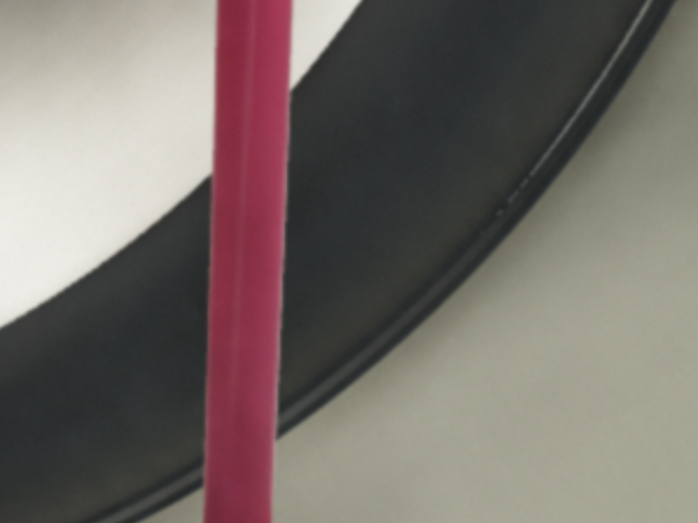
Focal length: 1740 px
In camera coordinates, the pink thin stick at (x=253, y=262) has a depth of 107 mm.
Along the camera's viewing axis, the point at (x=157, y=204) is 161 mm out.
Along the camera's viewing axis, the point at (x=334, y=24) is 158 mm out.
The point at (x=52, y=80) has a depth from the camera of 157 mm.
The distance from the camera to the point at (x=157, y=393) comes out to 170 mm.
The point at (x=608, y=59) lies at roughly 175 mm from the camera.
